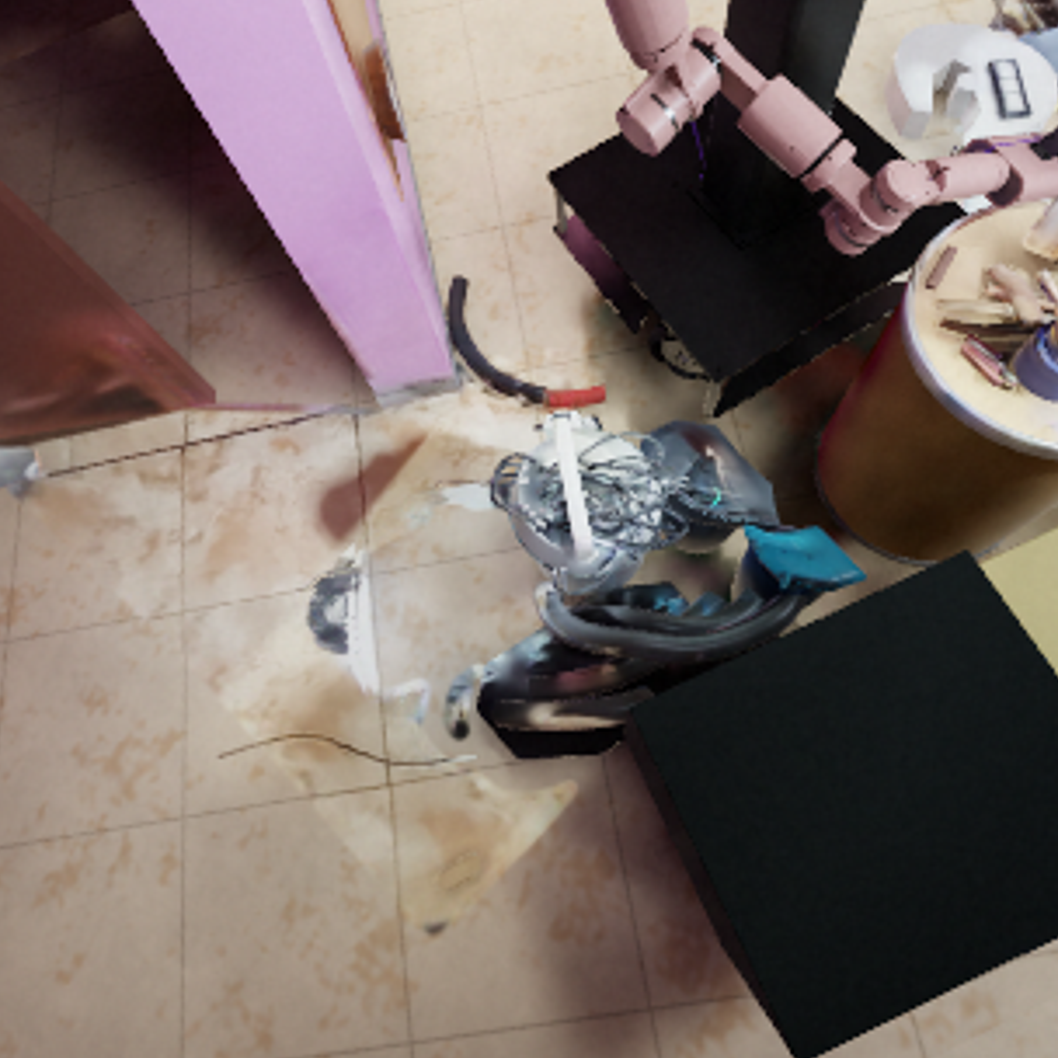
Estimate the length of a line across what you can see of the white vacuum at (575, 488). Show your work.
Actual size ≈ 28.7 cm
Edges: (575, 410), (575, 576)
Apparent size = 576 − 410 = 166 px
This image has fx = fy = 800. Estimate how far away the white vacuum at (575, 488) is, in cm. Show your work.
Distance from the camera = focal length × actual size / apparent size = 800 × 28.7 / 166 = 138.3 cm
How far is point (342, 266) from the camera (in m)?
1.333
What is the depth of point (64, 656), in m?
1.701
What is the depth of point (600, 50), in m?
2.160
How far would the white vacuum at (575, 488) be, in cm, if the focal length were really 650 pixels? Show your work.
Distance from the camera = focal length × actual size / apparent size = 650 × 28.7 / 166 = 112.4 cm
